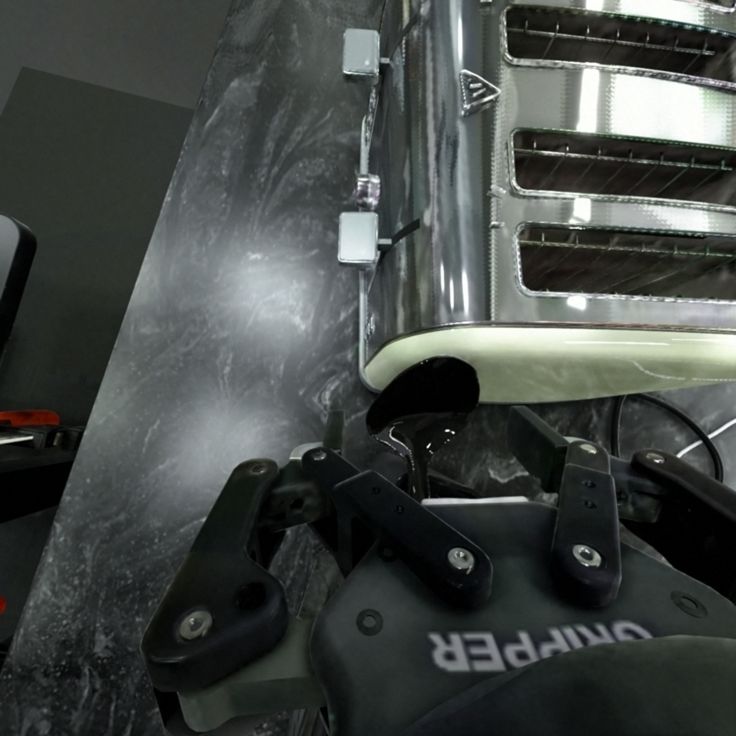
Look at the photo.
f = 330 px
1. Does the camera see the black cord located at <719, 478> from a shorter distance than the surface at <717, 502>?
no
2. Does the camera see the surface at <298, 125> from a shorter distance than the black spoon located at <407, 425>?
no
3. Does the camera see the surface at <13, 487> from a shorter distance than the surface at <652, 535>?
no
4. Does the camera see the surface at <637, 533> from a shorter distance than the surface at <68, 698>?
yes
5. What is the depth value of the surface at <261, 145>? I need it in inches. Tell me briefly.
The depth of the surface at <261, 145> is 13.2 inches.
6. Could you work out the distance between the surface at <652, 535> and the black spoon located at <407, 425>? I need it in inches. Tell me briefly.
Straight-line distance, the surface at <652, 535> to the black spoon located at <407, 425>: 4.3 inches.
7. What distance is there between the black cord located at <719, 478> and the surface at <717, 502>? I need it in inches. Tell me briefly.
The distance from the black cord located at <719, 478> to the surface at <717, 502> is 13.4 inches.
